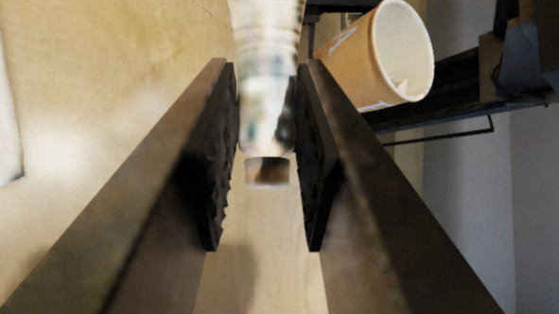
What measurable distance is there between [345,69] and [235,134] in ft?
0.604

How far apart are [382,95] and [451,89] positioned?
0.474 metres

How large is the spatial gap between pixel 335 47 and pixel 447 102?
0.501 metres

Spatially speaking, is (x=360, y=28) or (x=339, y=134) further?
(x=360, y=28)

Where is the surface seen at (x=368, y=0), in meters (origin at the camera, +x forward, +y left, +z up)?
(0.259, -0.088, 0.156)

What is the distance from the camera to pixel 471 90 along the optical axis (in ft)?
1.875

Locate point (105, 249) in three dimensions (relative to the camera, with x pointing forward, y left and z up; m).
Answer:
(0.022, 0.016, -0.008)

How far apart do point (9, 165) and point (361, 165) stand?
9.23 inches

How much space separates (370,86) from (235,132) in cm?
17.9

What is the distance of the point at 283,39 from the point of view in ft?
0.269

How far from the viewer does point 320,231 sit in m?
0.045

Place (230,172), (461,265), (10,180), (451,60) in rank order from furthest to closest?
(451,60) → (10,180) → (230,172) → (461,265)

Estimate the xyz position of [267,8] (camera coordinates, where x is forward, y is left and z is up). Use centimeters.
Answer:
(8.8, 0.4, 5.1)

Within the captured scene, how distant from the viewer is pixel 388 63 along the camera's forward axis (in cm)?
28.1

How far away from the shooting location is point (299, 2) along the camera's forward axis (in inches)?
3.63

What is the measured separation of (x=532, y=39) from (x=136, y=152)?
43.3 cm

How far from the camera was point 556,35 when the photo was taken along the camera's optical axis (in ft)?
0.842

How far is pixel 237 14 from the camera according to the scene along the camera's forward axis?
0.289ft

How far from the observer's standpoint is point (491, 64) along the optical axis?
0.491 metres

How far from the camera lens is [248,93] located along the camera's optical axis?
0.236 feet

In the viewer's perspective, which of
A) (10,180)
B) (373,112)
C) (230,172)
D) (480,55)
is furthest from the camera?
(373,112)

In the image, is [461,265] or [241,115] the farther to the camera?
[241,115]

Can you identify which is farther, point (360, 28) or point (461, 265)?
point (360, 28)
